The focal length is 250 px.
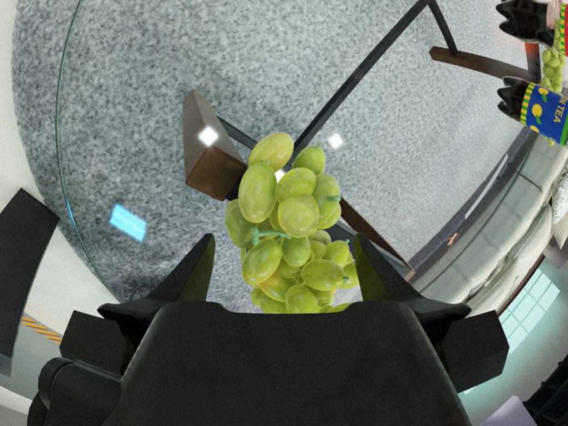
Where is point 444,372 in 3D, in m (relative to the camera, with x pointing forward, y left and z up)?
(0.022, -0.020, -0.020)

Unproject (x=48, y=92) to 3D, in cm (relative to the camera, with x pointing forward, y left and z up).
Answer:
(29.0, 47.5, 24.3)

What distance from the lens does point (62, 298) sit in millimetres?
564

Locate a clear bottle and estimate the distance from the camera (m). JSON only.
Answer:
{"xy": [539, 115], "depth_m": 0.164}

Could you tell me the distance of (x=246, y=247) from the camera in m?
0.155

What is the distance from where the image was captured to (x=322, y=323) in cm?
3.1

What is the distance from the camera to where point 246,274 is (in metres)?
0.137

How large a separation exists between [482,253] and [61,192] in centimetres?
182.9

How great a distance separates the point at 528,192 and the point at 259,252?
1.822 m

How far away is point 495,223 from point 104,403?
5.618ft

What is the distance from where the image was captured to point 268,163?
0.143 meters

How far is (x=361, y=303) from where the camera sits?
0.034 m

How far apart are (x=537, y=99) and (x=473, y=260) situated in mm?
1305

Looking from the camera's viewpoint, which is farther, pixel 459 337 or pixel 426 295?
pixel 426 295

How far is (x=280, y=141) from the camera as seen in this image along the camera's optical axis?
0.138 m

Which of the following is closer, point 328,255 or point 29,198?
point 328,255

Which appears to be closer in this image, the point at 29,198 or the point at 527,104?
the point at 527,104

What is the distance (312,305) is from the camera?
149mm
